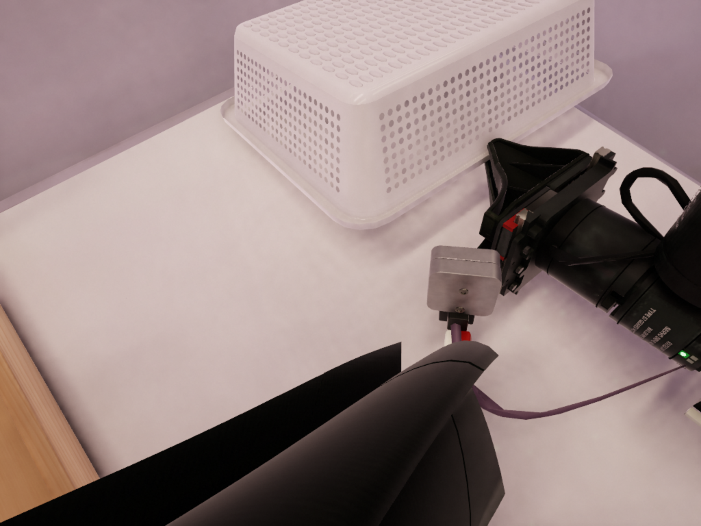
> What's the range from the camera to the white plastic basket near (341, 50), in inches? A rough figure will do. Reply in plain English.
The camera is 12 inches from the white plastic basket near (341, 50).
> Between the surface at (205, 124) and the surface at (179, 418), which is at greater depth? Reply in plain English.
the surface at (205, 124)
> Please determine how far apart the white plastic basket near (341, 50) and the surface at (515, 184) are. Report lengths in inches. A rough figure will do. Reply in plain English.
About 7 inches.
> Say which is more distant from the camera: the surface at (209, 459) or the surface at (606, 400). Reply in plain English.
Farther: the surface at (606, 400)
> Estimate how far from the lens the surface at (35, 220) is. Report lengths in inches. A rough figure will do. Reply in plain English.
16 inches from the camera.
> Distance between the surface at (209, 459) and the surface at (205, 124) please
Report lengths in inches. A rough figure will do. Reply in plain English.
19 inches
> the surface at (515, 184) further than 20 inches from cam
Nope
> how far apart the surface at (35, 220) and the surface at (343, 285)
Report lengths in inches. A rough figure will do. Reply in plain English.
It comes to 13 inches.
